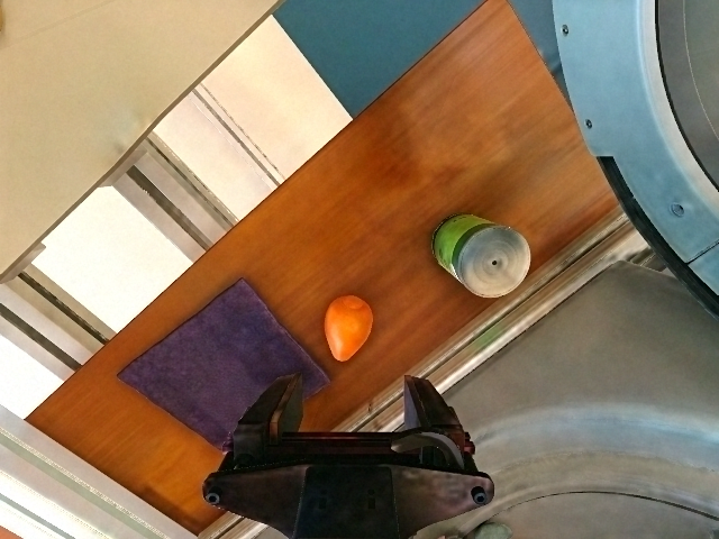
Q1. Is the green can near (484,252) still farther away than 8cm along the line the tool tip is pointing? Return a boolean.
A1. false

Q2. which way to nudge the arm for the green can near (484,252), left or right
A2. Right, no doubt.

Q3. In the wrist view, how should the gripper be shifted to sit in line with the surface at (176,414)? (Unit: cm) A rough figure will do.
A3. Translate 13cm left and 6cm down.

Q4. Relative to where the hand is now, is the surface at (519,124) left or right?
A4. Right, I think.

Q5. In your own frame, how far and which ways do you need to move to touch the surface at (538,152)? (Unit: cm) A rough figure will do.
A5. Estimate: 13cm right, 13cm up and 9cm forward.

Q6. In this wrist-cam shot, should you move up or down to point straight at the green can near (484,252)?
A6. Head up to aim at the green can near (484,252).

Q7. The surface at (519,124): how far above or below the gripper axis, as the wrist camera sees it? (Unit: cm) A rough figure will do.
A7. Target offset 15cm up.

